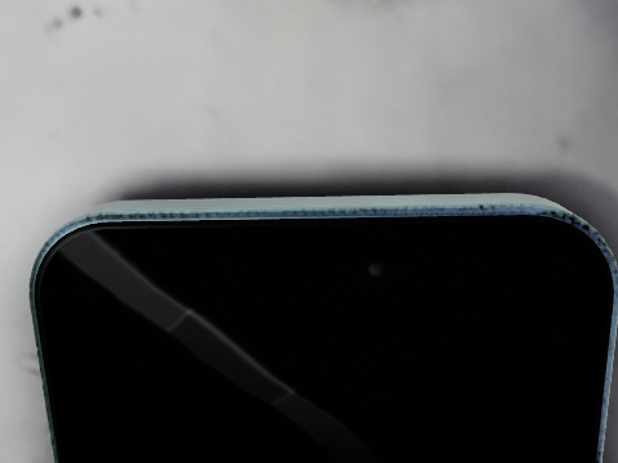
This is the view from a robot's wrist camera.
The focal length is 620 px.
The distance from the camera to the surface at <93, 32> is 78 mm.
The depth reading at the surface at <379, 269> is 72 mm.
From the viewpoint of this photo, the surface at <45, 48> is 78 mm away.
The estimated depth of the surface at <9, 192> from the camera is 83 mm.
